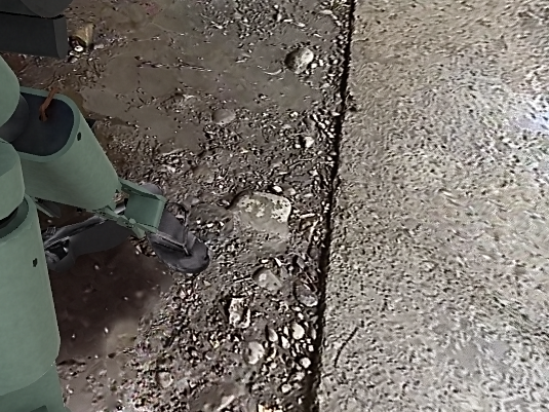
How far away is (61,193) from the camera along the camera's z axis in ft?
0.97

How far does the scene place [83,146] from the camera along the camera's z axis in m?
0.26

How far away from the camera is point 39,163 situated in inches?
9.50

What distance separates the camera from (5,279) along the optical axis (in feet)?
0.55

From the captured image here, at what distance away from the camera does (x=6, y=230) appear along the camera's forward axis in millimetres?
171

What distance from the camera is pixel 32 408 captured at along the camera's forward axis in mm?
238

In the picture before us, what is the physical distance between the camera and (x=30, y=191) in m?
0.31

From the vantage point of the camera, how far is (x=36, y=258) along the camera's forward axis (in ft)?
0.60

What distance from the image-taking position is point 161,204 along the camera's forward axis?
37.3 centimetres
